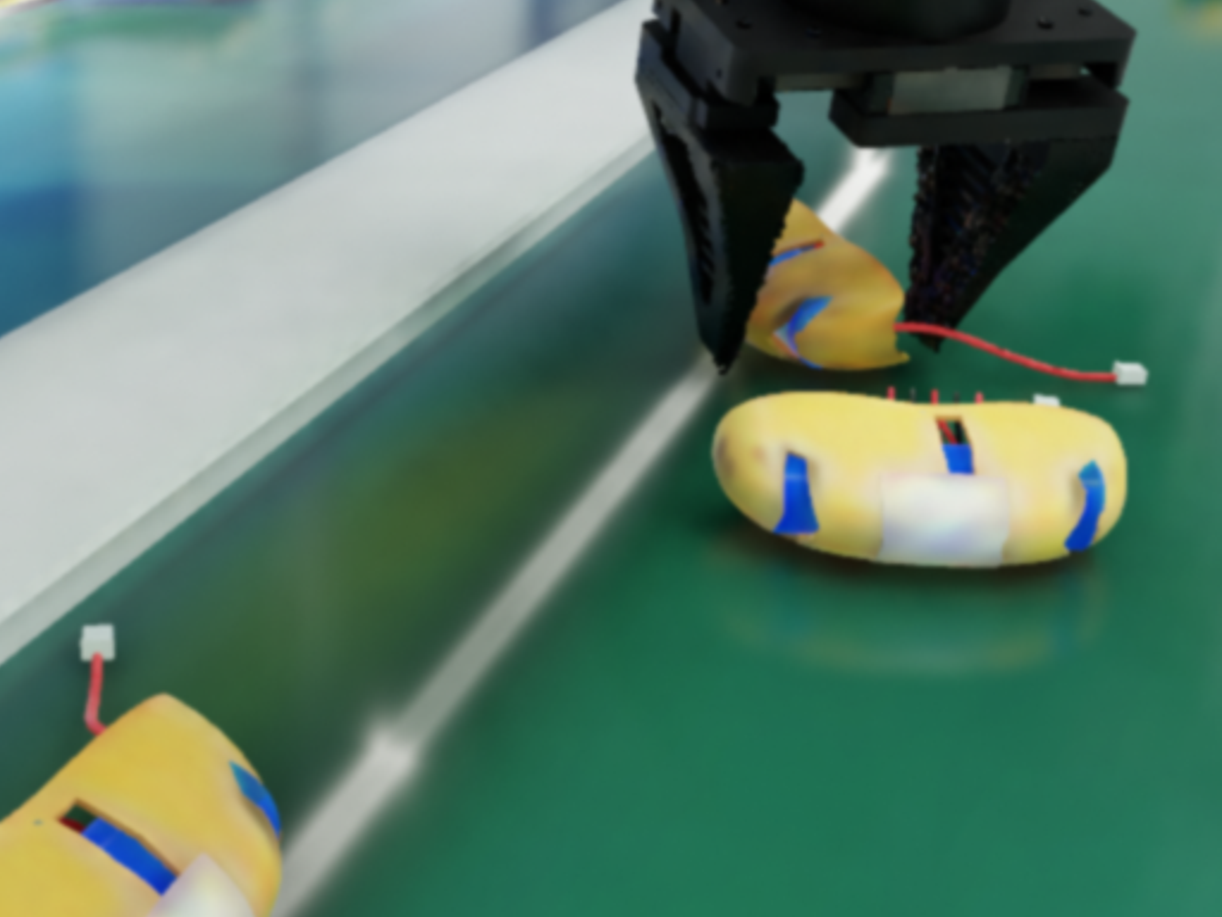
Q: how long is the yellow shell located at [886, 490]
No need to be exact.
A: roughly 9 centimetres
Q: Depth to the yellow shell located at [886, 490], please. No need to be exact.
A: roughly 39 centimetres
